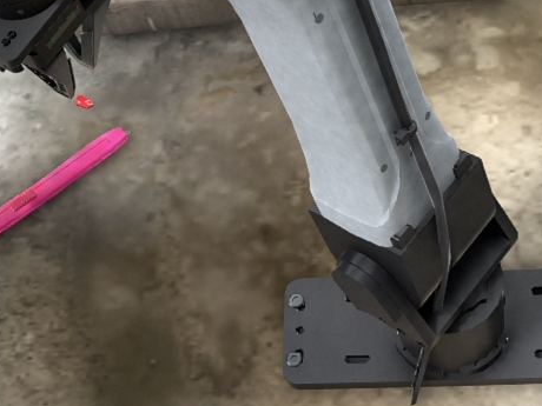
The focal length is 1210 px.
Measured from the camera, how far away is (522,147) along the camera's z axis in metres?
0.78

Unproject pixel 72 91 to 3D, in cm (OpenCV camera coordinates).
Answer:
(-13.4, -7.5, 82.3)

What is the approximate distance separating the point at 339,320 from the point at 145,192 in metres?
0.17

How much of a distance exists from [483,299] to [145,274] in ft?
0.78

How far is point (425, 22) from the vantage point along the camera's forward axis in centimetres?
84.6

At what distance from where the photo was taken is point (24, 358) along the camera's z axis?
30.39 inches

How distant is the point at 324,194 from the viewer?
0.59m

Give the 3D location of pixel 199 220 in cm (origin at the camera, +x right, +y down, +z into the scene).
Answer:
(-4.7, 1.2, 80.0)

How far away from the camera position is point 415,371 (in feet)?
2.32

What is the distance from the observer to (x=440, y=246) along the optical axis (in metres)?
0.61

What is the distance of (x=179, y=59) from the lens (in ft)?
2.86

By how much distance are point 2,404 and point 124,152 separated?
0.19 metres

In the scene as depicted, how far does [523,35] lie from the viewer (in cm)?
82.6
